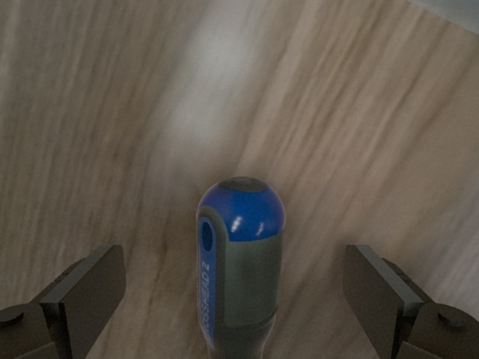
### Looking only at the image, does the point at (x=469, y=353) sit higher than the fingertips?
no

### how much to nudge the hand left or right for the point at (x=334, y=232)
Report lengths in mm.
right by 45

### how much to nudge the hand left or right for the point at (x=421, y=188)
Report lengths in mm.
right by 81

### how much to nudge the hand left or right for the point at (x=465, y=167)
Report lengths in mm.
right by 98

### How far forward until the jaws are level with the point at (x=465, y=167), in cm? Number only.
1.2

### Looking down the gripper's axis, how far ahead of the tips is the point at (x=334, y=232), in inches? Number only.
0.5

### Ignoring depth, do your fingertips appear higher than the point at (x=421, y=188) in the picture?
no

